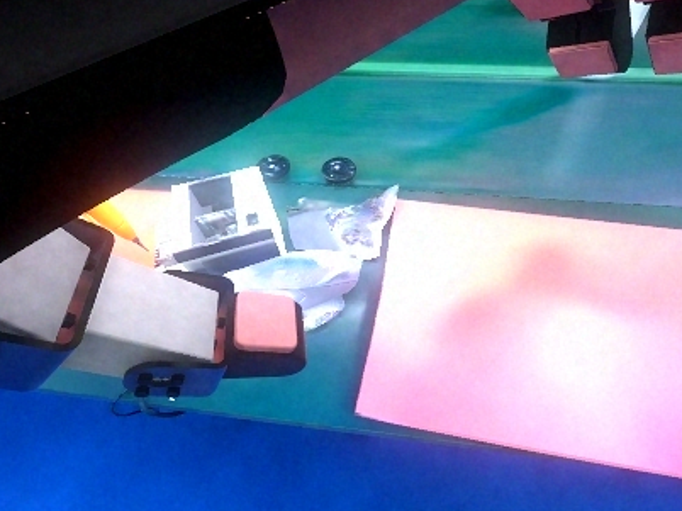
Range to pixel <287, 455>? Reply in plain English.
In this image, the depth of pixel <287, 455> is roughly 123.9 centimetres.

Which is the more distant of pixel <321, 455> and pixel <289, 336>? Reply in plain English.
Given pixel <321, 455> and pixel <289, 336>, the farther one from the lens is pixel <321, 455>.

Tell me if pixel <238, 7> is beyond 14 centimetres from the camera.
no

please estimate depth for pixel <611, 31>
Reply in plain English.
The estimated depth of pixel <611, 31> from the camera is 13.9 centimetres.

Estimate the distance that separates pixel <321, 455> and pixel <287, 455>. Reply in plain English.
As the crow flies, pixel <321, 455> to pixel <287, 455> is 10.7 centimetres.

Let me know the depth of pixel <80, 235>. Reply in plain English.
Looking through the camera, pixel <80, 235> is about 12.1 centimetres away.

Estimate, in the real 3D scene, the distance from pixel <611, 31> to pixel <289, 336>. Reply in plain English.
Pixel <611, 31> and pixel <289, 336> sit about 16.6 centimetres from each other.

